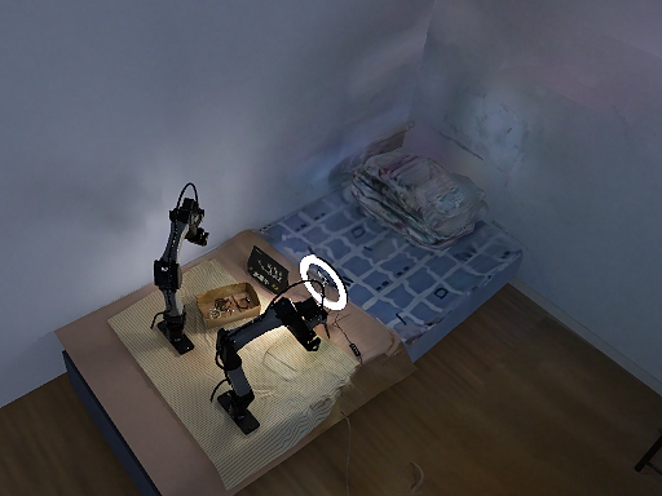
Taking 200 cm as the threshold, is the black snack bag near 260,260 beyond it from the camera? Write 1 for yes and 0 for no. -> 1
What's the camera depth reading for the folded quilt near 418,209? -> 319 cm
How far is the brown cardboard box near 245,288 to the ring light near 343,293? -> 62 cm
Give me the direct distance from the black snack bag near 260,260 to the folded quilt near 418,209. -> 85 cm
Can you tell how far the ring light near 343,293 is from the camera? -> 245 cm
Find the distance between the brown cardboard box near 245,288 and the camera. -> 289 cm
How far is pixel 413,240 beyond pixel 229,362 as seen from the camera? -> 119 cm
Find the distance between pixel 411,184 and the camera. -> 321 cm
